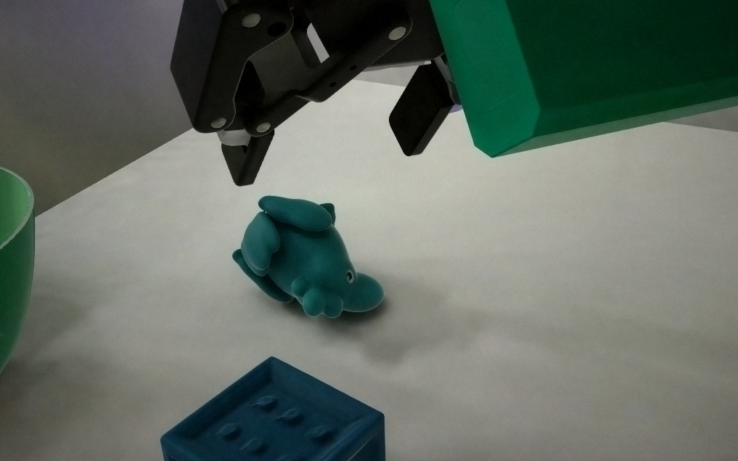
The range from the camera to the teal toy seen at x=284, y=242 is 16.0 inches.
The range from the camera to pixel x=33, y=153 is 39.8 inches.
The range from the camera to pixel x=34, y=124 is 38.8 inches.
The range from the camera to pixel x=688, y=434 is 13.2 inches.
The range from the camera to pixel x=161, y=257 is 18.7 inches.
